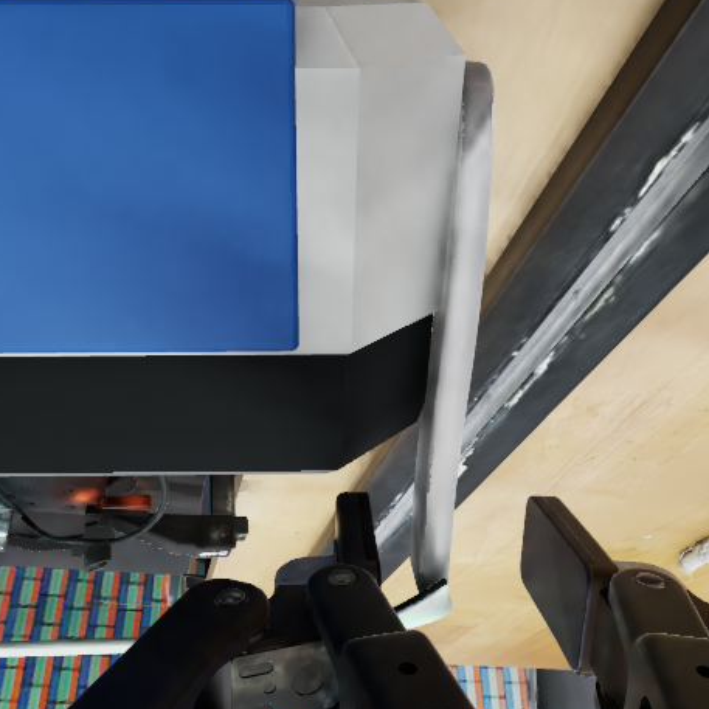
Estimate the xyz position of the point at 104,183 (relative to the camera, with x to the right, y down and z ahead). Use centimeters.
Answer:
(-4.6, -3.1, 13.1)

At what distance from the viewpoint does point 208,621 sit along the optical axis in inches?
4.05

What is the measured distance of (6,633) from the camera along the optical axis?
1.017m

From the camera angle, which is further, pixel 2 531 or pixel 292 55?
pixel 2 531

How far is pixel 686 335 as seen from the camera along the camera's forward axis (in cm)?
35.6

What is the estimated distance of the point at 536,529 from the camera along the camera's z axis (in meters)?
0.157

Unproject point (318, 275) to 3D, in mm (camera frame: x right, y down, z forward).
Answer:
(-7, -16, 143)

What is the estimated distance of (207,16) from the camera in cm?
12.0

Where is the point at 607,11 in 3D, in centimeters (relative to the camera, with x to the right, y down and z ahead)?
(7.5, -10.2, 22.4)

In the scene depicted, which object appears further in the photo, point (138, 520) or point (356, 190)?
point (138, 520)

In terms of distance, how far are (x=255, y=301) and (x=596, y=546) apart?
0.271 ft

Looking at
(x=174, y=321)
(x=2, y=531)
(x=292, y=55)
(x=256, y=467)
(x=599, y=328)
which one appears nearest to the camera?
(x=292, y=55)

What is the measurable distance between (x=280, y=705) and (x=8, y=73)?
115 mm

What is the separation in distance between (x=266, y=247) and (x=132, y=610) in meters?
1.087

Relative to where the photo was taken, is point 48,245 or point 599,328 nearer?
point 48,245

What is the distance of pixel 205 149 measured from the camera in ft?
0.424

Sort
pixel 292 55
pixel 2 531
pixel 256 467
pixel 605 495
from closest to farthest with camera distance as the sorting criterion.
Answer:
pixel 292 55 → pixel 256 467 → pixel 2 531 → pixel 605 495

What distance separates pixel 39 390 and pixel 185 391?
0.106 ft

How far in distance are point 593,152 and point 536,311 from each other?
7.8 centimetres

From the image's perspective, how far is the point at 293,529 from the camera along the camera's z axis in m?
0.532

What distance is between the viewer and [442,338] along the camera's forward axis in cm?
16.5

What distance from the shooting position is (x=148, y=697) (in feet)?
0.281
